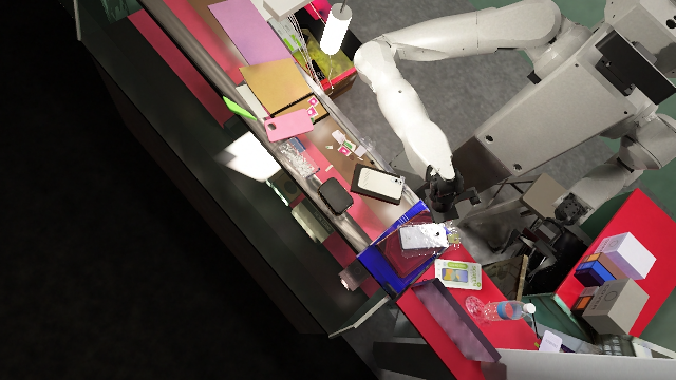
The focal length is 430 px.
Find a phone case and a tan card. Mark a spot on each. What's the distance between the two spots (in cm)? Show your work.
Phone case: at (421, 243), depth ≈ 132.8 cm
Tan card: at (278, 76), depth ≈ 143.7 cm
Difference in the image plane ≈ 71.8 cm
Depth difference = 143.7 − 132.8 = 10.9 cm
Straight-line distance = √(difference in the image plane² + depth difference²) = √(71.8² + 10.9²) = 72.6 cm
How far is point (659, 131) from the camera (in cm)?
103.5
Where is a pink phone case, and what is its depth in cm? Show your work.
Pixel: (302, 125)
Edges: (266, 132), (310, 119)
Size in the image = √((310 − 266)² + (132 − 119)²) = 46 px
Physical size ≈ 15.4 cm
Distance from the camera = focal length × physical size ÷ size in the image = 430 × 15.4 ÷ 46 = 144.0 cm
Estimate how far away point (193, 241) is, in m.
2.255
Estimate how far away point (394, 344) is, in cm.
200.9
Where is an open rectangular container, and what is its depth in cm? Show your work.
Pixel: (474, 349)
Edges: (422, 280), (487, 361)
Size in the image = √((487 − 422)² + (361 − 280)²) = 104 px
Physical size ≈ 28.3 cm
Distance from the camera = focal length × physical size ÷ size in the image = 430 × 28.3 ÷ 104 = 117.0 cm
